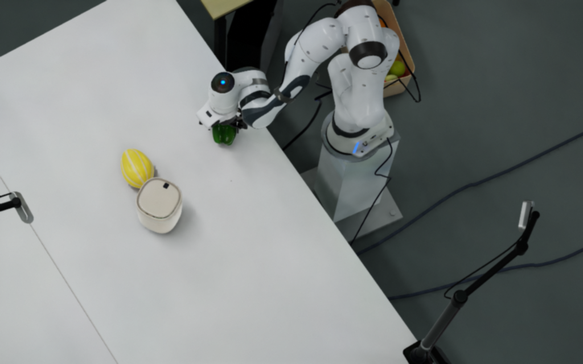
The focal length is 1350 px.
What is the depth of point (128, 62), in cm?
440.4
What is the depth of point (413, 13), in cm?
540.5
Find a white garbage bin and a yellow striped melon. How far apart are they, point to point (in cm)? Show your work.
White garbage bin: at (170, 198), depth ≈ 408.2 cm
Yellow striped melon: at (143, 166), depth ≈ 417.3 cm
Difference in the image plane ≈ 13.5 cm
Depth difference = 417.3 - 408.2 = 9.1 cm
Distance = sqrt(difference in the image plane^2 + depth difference^2) = sqrt(13.5^2 + 9.1^2) = 16.3 cm
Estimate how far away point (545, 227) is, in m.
5.085
